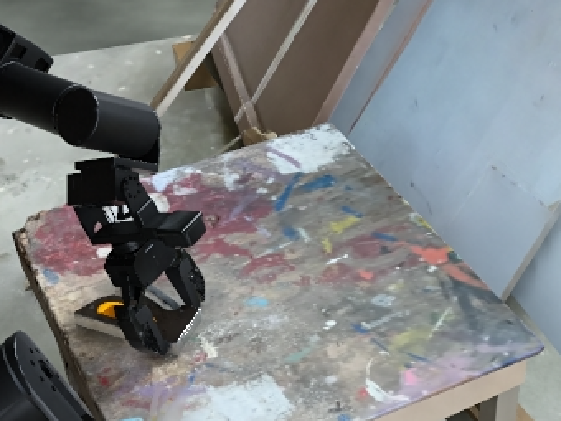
Estimate the distance from the camera to the surface at (231,25). No need to be exact. 279 centimeters.
Would you say the surface at (513,345) lies more than 100 centimeters from where the camera is? Yes.
Can you tell how far the surface at (170,360) is from the camera? No need to be exact. 144 centimeters.
Could you estimate how far the surface at (492,182) is from the camera? No need to be exact. 222 centimeters.
